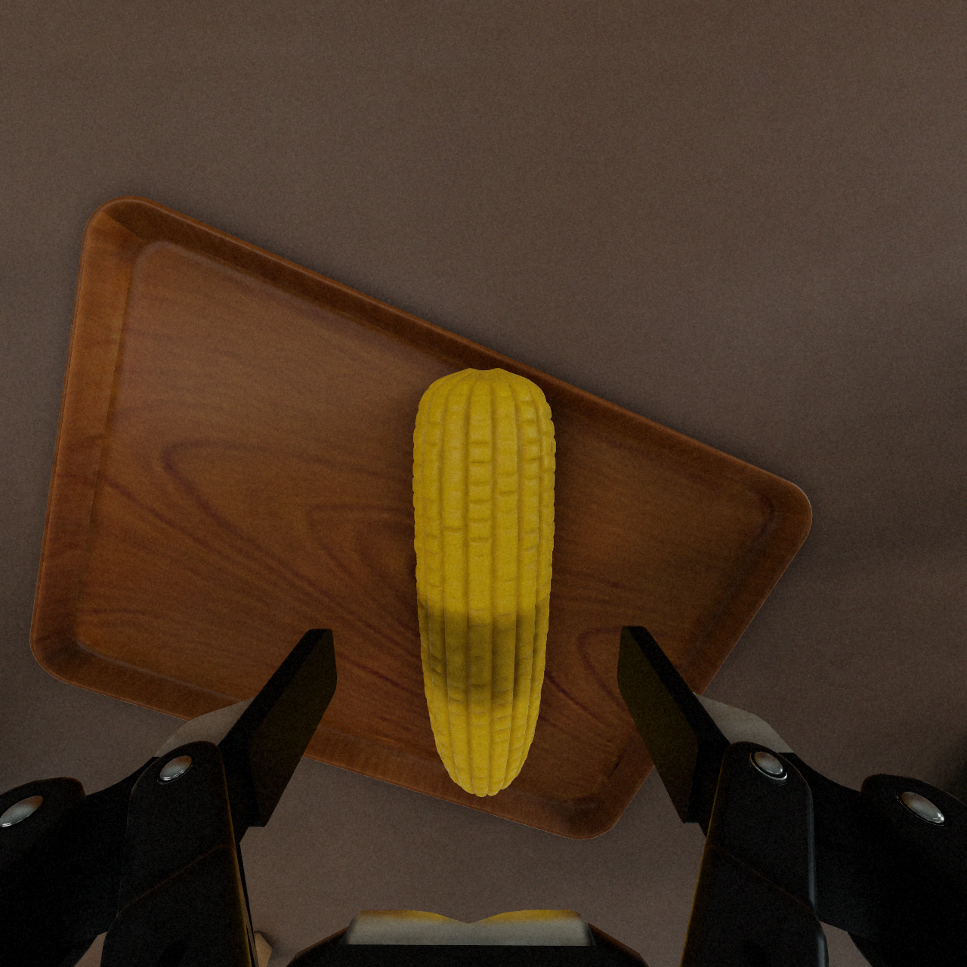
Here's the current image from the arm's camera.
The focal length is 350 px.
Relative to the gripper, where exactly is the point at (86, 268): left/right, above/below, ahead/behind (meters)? 0.141 metres left, 0.121 metres up, 0.035 metres forward
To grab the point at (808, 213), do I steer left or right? right
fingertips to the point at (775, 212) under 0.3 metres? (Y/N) Y
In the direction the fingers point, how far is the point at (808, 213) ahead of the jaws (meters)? 0.052 metres
